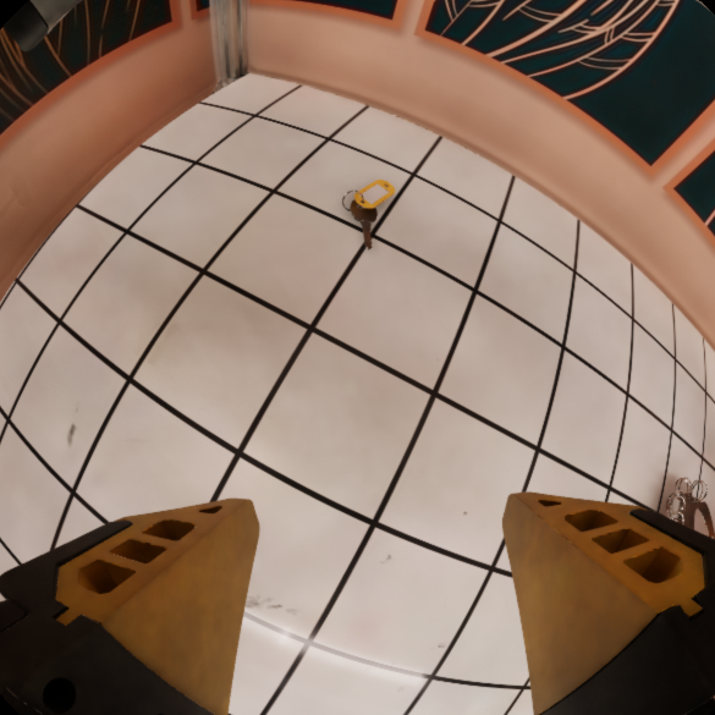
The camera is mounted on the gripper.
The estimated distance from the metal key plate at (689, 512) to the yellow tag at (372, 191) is 0.455 meters.
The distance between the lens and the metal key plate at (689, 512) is 0.199 meters.
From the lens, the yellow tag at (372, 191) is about 0.284 meters away.
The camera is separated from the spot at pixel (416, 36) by 0.267 meters.
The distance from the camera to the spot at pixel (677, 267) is 0.325 meters.
